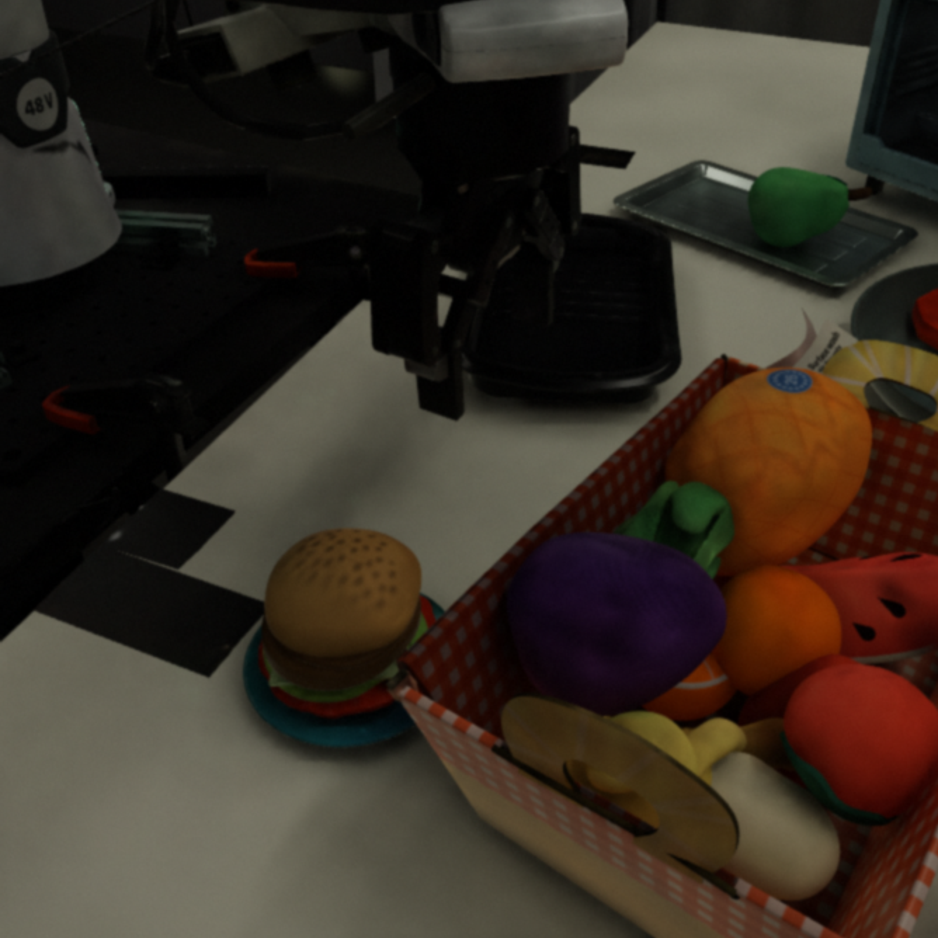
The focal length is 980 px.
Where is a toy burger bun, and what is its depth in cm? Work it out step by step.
Position in the image: (340, 577)
Endpoints: (265, 592), (419, 592)
Size in pixels = 419 - 265 = 154 px
True size ≈ 6.6 cm
Depth = focal length × true size / size in pixels = 980 × 6.6 / 154 = 42.0 cm
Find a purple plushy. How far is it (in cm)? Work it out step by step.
Position in the image: (653, 604)
Endpoints: (509, 585), (707, 656)
Size in pixels = √((707 - 509)² + (656 - 585)²) = 210 px
True size ≈ 7.6 cm
Depth = focal length × true size / size in pixels = 980 × 7.6 / 210 = 35.5 cm
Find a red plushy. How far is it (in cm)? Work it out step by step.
Position in the image: (851, 757)
Endpoints: (809, 790), (913, 686)
Size in pixels = √((913 - 809)² + (790 - 686)²) = 147 px
True size ≈ 5.2 cm
Depth = focal length × true size / size in pixels = 980 × 5.2 / 147 = 34.7 cm
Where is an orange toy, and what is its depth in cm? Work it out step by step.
Position in the image: (750, 485)
Endpoints: (699, 410), (843, 511)
Size in pixels = √((843 - 699)² + (511 - 410)²) = 176 px
True size ≈ 7.8 cm
Depth = focal length × true size / size in pixels = 980 × 7.8 / 176 = 43.4 cm
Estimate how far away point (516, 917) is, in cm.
37.2
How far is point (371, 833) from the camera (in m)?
0.398
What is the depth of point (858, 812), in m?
0.339
